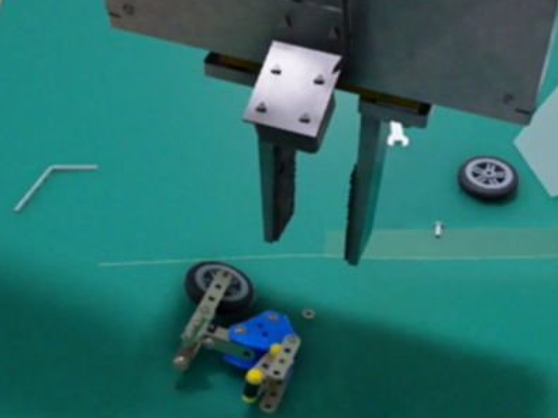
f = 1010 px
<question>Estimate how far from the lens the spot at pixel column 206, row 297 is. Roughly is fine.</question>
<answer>48 cm</answer>
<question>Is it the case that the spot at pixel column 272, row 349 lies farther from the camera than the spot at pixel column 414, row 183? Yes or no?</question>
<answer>No</answer>
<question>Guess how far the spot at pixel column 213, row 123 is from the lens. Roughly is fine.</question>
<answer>62 cm</answer>
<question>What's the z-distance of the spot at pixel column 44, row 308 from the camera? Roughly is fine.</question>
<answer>50 cm</answer>
